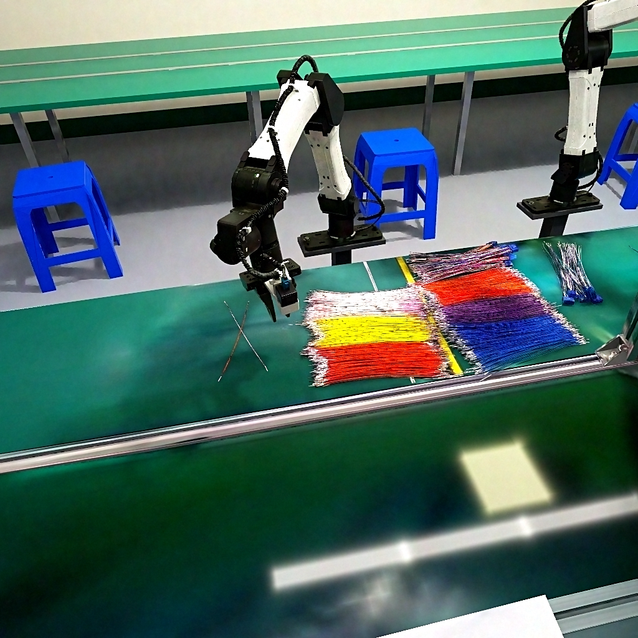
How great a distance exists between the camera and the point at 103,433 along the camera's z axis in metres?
0.881

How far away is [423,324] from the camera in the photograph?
3.468 feet

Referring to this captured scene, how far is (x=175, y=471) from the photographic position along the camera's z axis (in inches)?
32.32

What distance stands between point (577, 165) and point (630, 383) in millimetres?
622

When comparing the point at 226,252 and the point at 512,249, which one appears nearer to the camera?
the point at 226,252

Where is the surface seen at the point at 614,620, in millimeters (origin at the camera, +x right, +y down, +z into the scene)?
(358, 366, 633)

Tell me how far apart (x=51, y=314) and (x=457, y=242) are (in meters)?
2.032

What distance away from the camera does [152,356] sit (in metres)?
1.025

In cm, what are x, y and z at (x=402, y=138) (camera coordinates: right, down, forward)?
(40.8, -87.8, 254.1)

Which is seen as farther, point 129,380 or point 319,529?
point 129,380

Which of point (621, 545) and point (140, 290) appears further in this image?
point (140, 290)

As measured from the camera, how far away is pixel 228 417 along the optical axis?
903 mm

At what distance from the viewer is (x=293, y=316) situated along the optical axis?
1.106 metres

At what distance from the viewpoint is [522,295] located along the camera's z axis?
1125mm

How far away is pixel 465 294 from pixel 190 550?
0.740m

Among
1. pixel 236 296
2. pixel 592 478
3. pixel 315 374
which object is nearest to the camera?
pixel 592 478

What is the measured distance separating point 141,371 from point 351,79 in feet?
6.622

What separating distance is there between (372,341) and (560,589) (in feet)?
1.688

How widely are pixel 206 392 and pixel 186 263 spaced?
175.5cm

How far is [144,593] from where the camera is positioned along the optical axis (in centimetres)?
67.9

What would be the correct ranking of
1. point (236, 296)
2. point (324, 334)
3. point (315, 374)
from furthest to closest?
1. point (236, 296)
2. point (324, 334)
3. point (315, 374)

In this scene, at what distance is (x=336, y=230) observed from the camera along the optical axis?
1269 mm

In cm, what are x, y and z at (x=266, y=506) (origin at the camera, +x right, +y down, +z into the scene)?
(-7.7, 27.6, 76.9)
